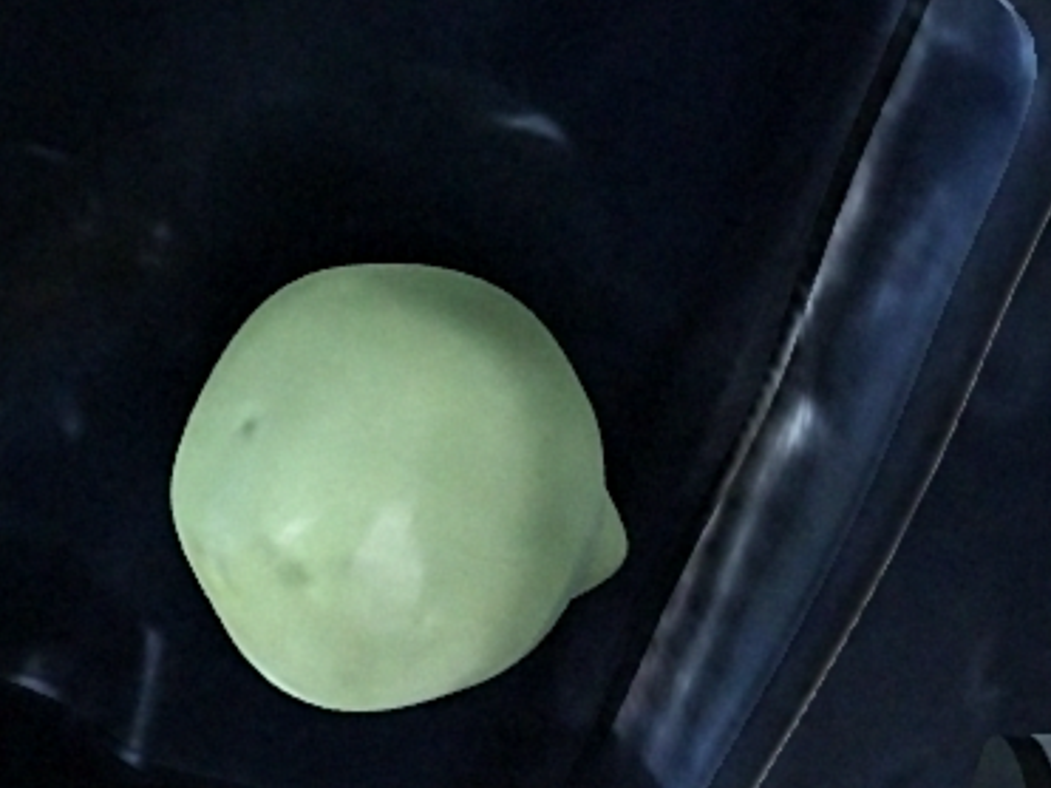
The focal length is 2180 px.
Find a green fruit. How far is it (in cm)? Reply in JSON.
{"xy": [432, 537], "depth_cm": 16.4}
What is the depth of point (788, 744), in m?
0.184
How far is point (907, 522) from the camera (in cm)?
16.3
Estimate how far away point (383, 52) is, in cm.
17.6
